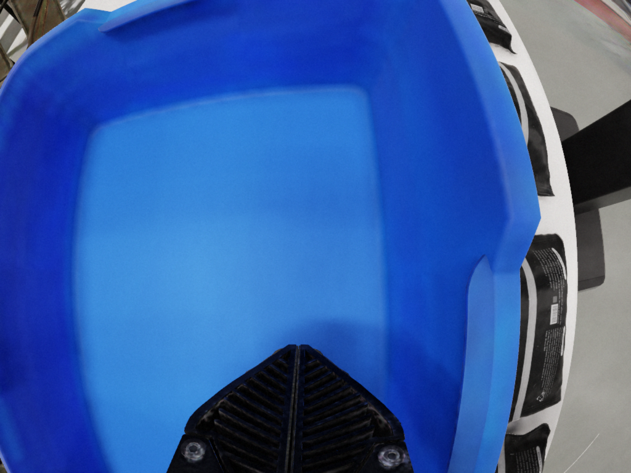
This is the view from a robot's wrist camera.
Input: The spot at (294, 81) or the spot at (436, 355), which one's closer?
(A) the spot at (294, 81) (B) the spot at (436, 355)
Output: (B)
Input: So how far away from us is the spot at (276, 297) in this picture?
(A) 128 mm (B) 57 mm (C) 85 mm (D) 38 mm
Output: (A)
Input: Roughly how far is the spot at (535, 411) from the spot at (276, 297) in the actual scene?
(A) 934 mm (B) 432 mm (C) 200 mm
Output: (C)
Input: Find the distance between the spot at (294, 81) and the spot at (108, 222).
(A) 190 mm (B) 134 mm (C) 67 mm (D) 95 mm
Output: (B)
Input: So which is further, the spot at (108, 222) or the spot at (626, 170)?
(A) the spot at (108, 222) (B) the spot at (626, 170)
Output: (B)
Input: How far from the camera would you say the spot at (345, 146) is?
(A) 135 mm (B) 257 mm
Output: (A)
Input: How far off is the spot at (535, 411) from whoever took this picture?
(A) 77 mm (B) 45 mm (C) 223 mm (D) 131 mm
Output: (D)
